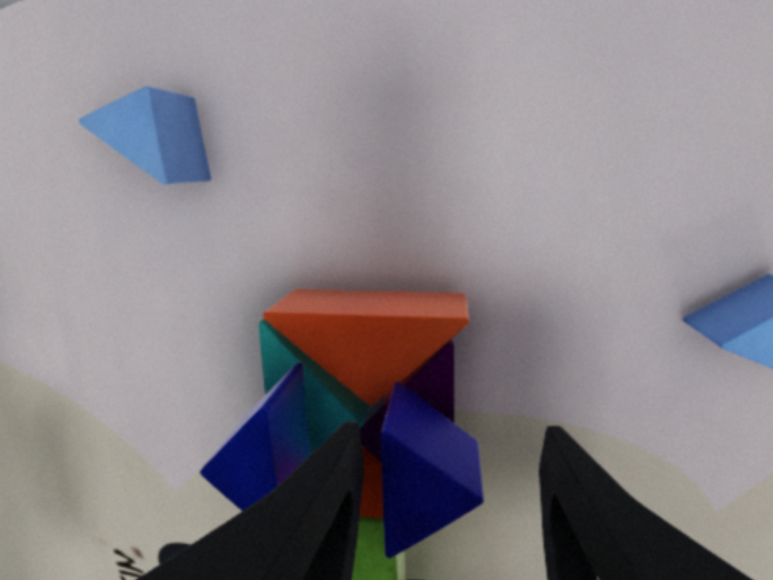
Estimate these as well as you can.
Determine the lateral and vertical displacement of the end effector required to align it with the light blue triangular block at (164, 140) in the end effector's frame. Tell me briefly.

Roughly 7.8cm left and 6.1cm up.

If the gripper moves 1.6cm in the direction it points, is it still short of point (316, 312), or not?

Yep.

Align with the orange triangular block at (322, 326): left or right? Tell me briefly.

Going by the photo, left.

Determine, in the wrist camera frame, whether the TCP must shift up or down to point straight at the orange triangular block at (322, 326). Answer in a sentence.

The answer is up.

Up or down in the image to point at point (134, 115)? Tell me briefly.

Up, in the image.

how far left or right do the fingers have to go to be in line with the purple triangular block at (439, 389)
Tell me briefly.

About 0.4cm left.

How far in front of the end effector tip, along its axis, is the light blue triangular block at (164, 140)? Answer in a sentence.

The light blue triangular block at (164, 140) is 4.4cm ahead.

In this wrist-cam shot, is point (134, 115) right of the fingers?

Nope.

